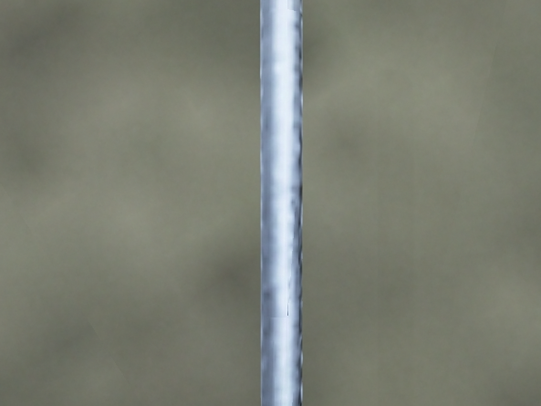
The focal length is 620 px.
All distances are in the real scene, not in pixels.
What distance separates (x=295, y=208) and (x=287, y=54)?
2.2 centimetres

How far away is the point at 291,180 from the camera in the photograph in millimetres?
90

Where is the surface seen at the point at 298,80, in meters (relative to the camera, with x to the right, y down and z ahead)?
(0.004, -0.018, 0.090)

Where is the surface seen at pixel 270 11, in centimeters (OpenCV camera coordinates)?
(0.0, -2.7, 8.9)

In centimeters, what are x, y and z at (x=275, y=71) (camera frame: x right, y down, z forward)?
(0.1, -1.9, 8.9)

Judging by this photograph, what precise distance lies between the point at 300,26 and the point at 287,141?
1.7 cm

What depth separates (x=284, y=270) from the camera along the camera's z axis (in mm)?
90

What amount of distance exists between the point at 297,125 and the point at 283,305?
0.026m

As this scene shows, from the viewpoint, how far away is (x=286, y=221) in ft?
0.294

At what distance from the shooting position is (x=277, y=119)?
0.089m

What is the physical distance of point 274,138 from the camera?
8.9 cm

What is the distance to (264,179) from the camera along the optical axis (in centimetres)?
9.1

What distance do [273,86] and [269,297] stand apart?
0.031 metres

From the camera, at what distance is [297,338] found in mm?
91

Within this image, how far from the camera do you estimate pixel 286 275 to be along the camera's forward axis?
0.295 ft

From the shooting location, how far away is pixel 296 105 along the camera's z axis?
0.090 m
